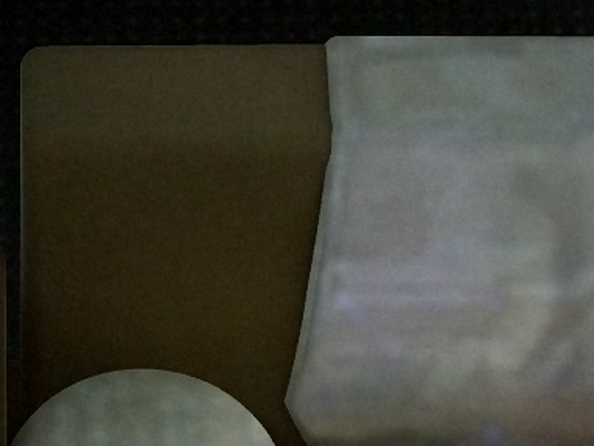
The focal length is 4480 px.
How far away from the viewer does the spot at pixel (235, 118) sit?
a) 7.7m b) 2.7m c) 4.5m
c
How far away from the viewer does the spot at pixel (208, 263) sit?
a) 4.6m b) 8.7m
a
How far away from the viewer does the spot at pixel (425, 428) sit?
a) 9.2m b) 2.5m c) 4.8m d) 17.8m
c
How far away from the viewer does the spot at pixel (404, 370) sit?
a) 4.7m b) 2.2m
a
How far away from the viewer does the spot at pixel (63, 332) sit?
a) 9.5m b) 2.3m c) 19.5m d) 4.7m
d
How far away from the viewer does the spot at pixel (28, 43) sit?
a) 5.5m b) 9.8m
a
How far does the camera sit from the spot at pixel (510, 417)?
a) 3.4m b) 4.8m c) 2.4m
b
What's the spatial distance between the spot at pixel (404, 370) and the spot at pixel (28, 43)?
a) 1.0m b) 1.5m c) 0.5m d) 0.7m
a
